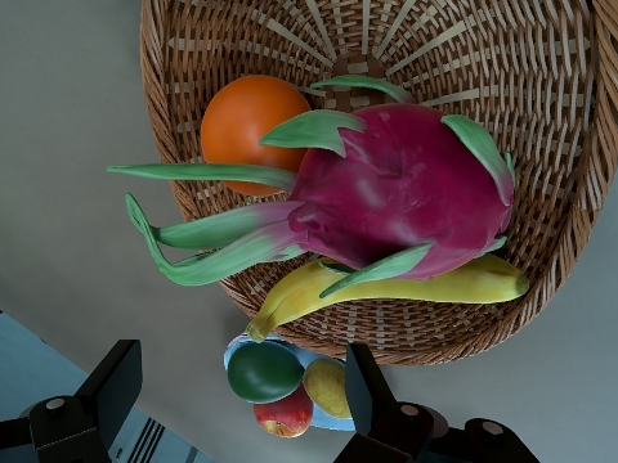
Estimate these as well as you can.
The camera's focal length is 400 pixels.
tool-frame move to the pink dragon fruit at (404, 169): Right: 0.071 meters, then up: 0.072 meters, then forward: 0.035 meters
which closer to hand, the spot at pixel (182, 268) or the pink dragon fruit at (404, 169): The spot at pixel (182, 268)
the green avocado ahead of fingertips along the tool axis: 0.238 meters
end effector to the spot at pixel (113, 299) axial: 0.357 meters
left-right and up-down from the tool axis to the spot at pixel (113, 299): Left: 0.198 meters, then down: 0.111 meters
